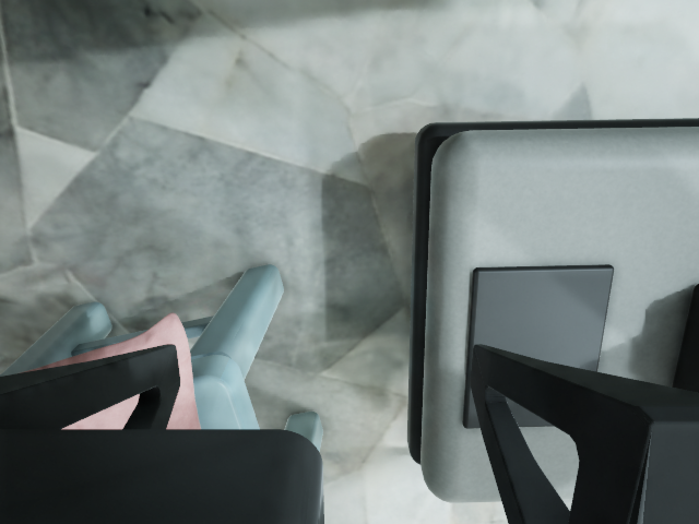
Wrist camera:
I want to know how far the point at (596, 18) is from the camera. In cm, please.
61.6 cm
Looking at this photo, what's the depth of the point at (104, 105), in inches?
25.0 in
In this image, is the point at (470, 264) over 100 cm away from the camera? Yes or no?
no
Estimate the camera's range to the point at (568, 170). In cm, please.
47.0 cm
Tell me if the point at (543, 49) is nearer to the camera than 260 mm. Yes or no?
no
